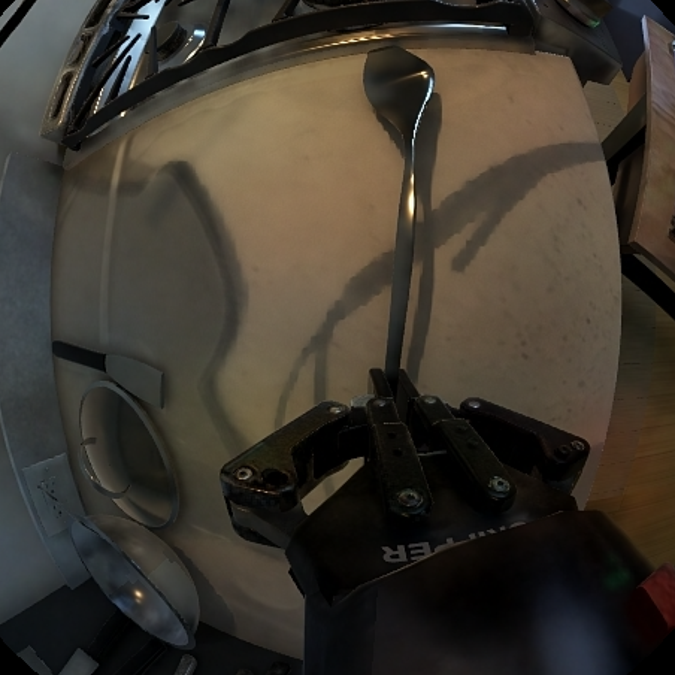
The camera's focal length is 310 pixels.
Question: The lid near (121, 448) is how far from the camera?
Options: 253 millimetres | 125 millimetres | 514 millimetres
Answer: 253 millimetres

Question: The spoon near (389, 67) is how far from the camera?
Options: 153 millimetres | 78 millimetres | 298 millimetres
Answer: 153 millimetres

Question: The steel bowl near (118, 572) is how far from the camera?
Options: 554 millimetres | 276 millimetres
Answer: 276 millimetres

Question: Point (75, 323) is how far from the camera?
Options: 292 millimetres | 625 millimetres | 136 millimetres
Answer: 292 millimetres

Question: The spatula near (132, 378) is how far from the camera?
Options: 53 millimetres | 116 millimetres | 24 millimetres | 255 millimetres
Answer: 255 millimetres

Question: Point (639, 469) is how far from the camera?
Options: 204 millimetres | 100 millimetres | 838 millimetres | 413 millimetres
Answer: 838 millimetres

